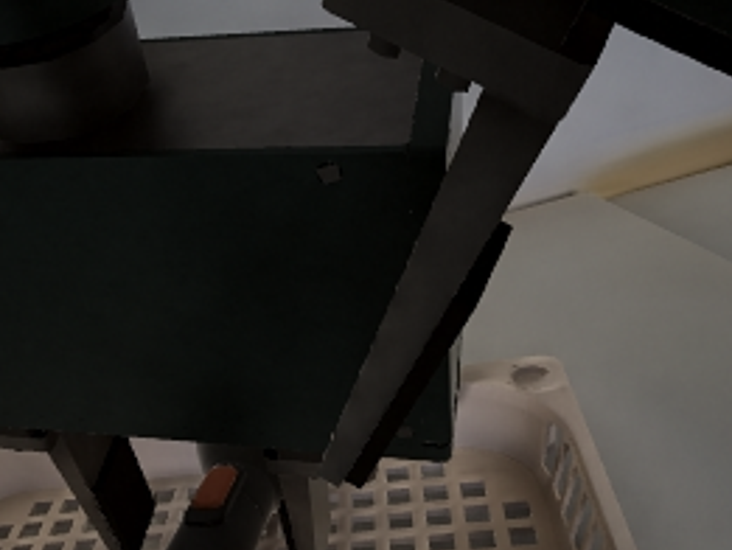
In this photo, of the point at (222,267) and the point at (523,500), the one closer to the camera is the point at (222,267).
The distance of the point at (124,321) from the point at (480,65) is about 113 mm.
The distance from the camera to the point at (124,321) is 178 mm.
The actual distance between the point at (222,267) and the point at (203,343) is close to 23 mm.
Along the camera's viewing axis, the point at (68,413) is 204 mm out.
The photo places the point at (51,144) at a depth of 155 mm.
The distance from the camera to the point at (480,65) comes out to 88 mm.
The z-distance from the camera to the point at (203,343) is 180 mm.
